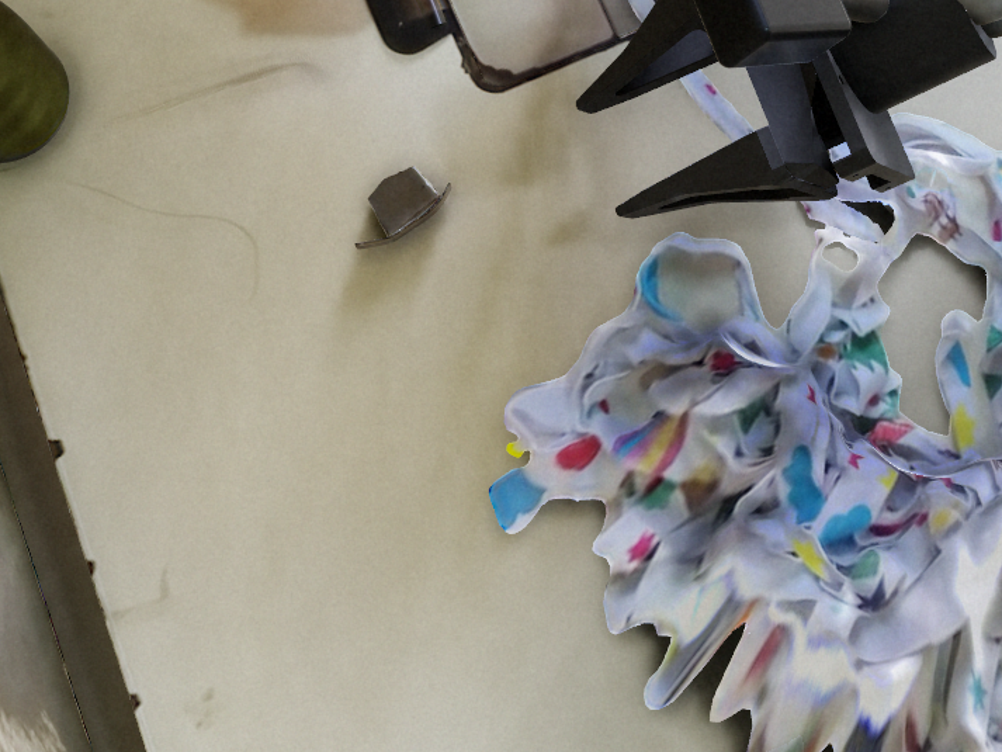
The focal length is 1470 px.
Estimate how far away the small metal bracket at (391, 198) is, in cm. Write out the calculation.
Actual size ~ 2.4 cm
Edges: (380, 181), (412, 228)
Apparent size = sqrt((412 - 380)**2 + (228 - 181)**2) = 57 px
Distance = focal length * actual size / apparent size = 1470 * 2.4 / 57 = 61.9 cm
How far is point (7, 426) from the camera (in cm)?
67.8
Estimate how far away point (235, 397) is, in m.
0.617
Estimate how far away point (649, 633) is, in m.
0.577
